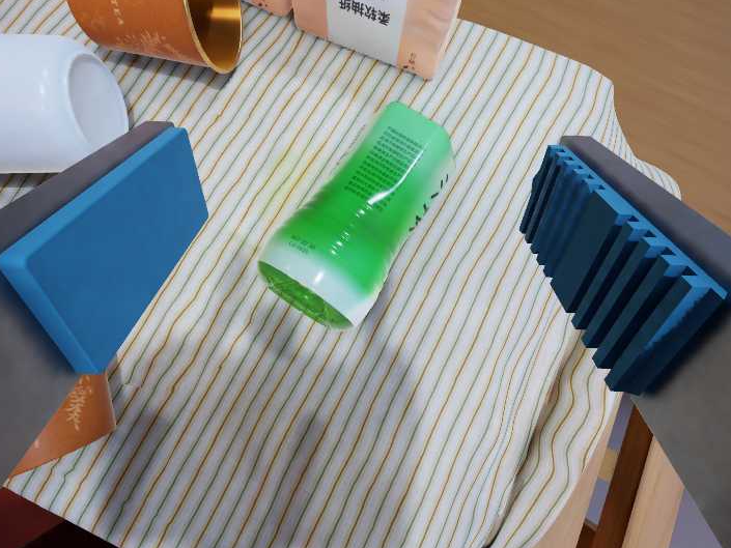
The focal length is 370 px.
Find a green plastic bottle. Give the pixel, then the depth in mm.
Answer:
(352,211), 187 mm

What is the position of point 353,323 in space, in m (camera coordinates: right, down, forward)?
(-0.007, 0.026, 0.193)

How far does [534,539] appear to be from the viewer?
9.08 inches

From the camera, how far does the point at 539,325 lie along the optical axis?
0.24 m

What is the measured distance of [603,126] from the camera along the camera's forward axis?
0.908 feet

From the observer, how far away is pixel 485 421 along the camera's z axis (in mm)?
223

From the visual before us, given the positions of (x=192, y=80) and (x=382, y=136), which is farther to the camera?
(x=192, y=80)

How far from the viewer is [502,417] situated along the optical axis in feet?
0.75

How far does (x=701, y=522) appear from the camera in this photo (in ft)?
2.01

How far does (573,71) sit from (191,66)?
27.9 centimetres

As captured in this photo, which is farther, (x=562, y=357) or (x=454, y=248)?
(x=562, y=357)

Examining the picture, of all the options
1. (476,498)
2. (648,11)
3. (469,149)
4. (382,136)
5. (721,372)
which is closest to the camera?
(721,372)

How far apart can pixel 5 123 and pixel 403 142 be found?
0.21 metres

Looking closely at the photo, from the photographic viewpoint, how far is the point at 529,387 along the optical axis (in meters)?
0.25

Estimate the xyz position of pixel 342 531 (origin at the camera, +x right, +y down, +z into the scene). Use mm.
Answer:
(-13, 143, 204)

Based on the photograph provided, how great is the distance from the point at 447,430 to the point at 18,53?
0.996 feet

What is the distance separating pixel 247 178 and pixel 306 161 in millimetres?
43

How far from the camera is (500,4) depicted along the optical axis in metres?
0.67
